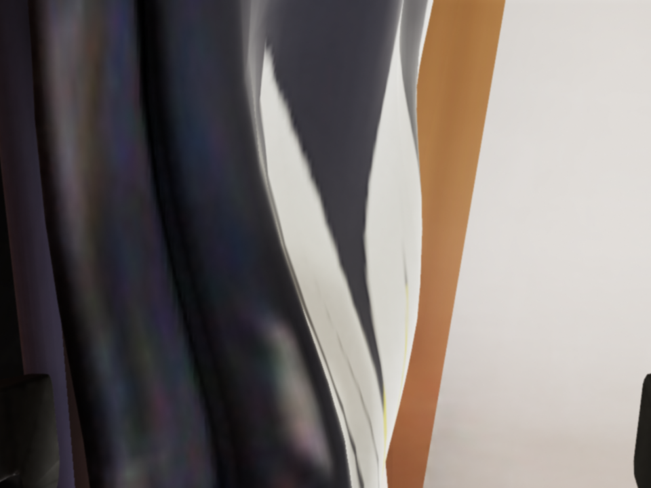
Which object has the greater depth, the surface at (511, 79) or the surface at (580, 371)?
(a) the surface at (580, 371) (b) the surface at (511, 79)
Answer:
a
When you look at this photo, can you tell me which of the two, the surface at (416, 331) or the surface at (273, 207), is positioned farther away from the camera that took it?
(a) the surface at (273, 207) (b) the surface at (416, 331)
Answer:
b
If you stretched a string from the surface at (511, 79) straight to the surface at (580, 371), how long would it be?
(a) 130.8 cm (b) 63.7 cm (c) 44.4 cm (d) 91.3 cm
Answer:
c
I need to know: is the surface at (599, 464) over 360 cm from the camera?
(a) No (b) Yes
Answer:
a
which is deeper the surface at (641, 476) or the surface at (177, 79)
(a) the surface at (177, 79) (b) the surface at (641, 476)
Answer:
b
